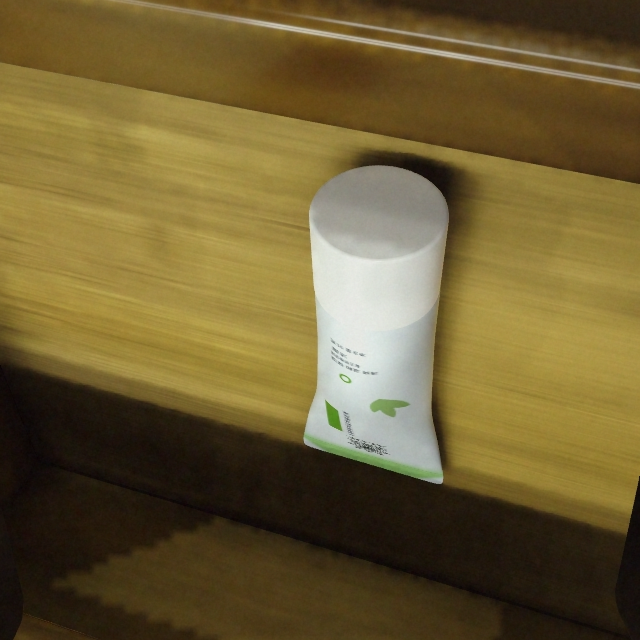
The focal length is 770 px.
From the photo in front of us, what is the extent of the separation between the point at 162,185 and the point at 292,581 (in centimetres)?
23.8

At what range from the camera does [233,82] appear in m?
0.10

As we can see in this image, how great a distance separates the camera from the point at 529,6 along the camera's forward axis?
0.09 m

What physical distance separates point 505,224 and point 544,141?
0.17 metres

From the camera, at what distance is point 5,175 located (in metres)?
0.31

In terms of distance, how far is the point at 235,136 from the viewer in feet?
0.85

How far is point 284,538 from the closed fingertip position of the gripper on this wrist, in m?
0.35

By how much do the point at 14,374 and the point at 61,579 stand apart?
114 millimetres

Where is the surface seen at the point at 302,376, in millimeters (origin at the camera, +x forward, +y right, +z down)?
(338, -8, 25)

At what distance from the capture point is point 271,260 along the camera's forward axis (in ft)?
0.97

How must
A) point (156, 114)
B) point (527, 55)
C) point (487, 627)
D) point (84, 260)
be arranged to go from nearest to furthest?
point (527, 55) < point (156, 114) < point (84, 260) < point (487, 627)

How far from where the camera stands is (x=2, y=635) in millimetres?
87

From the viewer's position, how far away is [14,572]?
91mm

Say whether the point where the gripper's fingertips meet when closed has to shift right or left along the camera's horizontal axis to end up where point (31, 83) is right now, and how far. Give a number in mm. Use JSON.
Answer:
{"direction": "left", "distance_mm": 102}

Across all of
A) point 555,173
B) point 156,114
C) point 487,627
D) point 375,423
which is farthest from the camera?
point 487,627

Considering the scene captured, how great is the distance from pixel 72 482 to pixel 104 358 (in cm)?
12.2

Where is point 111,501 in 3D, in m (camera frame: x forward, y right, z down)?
(0.450, -0.122, 0.106)

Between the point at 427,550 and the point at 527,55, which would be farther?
the point at 427,550

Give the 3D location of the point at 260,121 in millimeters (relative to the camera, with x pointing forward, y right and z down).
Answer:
(253, -20, -65)

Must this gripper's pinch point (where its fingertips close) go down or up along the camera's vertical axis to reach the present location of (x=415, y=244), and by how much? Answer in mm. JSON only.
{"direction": "up", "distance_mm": 44}

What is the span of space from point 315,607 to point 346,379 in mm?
195

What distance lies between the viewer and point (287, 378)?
1.123 feet

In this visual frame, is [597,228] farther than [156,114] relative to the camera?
No

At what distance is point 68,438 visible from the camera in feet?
1.44

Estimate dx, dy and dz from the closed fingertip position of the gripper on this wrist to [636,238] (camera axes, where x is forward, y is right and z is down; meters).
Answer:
(0.144, 0.099, -0.048)

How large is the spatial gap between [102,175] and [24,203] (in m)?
0.05

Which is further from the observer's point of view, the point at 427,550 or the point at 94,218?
the point at 427,550
